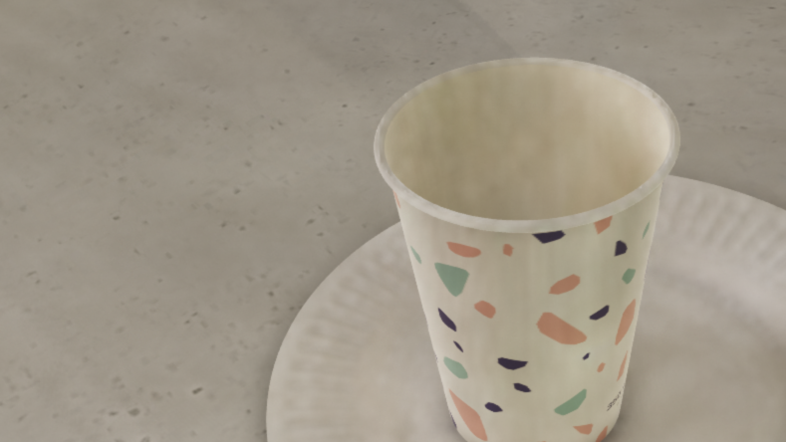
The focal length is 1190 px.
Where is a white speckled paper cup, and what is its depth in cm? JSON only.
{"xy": [544, 364], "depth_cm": 35.7}
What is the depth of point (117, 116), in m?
0.577
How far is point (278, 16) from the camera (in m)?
0.650
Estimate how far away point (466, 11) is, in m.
0.645
